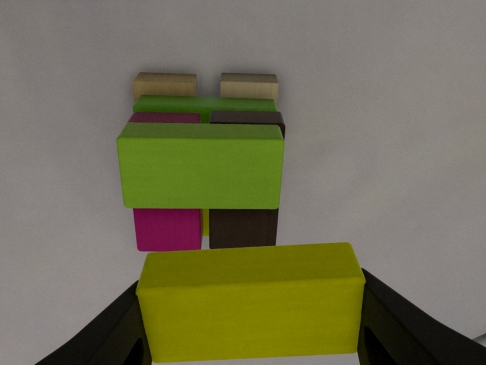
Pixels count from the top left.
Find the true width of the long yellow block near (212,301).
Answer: 2.9 cm
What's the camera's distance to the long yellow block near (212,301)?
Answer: 10.1 cm
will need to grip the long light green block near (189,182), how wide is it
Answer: 3.0 cm
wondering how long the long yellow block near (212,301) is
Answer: 5.4 cm
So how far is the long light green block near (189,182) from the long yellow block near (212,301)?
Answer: 5.3 cm
